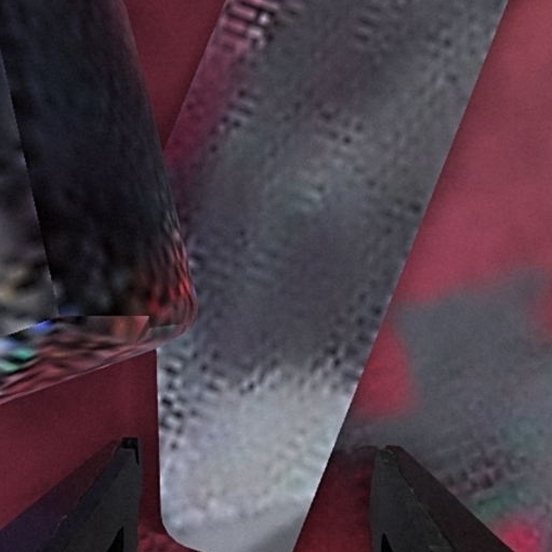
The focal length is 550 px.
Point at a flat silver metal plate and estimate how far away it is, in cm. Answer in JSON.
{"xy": [353, 14], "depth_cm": 8.7}
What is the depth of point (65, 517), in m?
0.067
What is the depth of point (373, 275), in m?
0.086
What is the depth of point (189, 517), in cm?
8.8
